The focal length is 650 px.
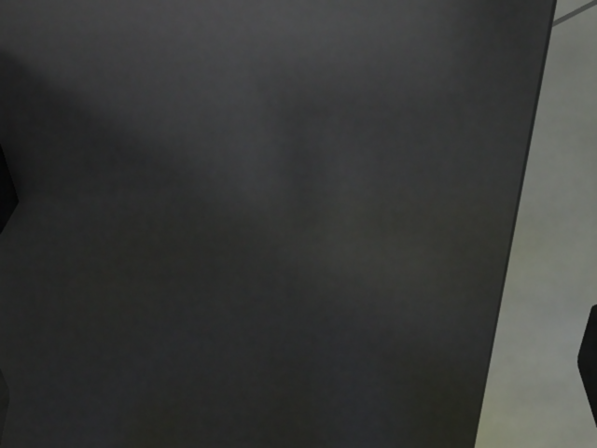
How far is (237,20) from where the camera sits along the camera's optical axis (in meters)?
0.25

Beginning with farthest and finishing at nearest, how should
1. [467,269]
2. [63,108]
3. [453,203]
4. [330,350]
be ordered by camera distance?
[330,350]
[467,269]
[453,203]
[63,108]

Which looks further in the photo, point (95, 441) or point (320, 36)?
point (95, 441)

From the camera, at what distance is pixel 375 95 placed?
0.27m

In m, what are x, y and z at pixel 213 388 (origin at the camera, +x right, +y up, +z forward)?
(-0.048, -0.093, 0.368)

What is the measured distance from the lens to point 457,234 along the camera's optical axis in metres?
0.32

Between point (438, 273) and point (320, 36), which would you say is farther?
point (438, 273)

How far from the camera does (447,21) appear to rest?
258 millimetres

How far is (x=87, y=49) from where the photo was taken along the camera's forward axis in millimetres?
257

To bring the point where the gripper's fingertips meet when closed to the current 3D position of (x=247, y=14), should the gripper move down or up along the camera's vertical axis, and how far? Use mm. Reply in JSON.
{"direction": "up", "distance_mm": 102}

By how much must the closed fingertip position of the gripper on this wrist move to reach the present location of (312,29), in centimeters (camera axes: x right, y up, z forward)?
(0.6, 9.8, 14.6)

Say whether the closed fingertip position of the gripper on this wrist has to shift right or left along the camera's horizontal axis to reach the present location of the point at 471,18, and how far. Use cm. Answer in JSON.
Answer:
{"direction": "right", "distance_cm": 6.9}

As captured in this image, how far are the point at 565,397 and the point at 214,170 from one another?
2.039 ft

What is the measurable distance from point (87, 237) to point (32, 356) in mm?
87

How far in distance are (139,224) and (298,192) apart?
0.07 m

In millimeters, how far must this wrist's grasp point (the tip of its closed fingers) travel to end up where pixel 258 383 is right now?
267

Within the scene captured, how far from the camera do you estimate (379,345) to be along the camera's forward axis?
14.01 inches

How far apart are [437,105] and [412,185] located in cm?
4.0

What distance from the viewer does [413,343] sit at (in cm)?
35.6

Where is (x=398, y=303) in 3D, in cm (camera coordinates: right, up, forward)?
(5.2, -4.1, 34.0)

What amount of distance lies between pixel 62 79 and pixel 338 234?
0.458 ft

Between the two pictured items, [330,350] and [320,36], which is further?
[330,350]

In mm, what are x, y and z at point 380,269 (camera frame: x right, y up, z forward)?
(41, -23, 326)

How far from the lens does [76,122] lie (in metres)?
0.27

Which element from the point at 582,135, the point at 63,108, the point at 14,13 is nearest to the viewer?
the point at 14,13

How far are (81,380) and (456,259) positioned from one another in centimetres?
21.2

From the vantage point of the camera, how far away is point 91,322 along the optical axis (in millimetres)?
336
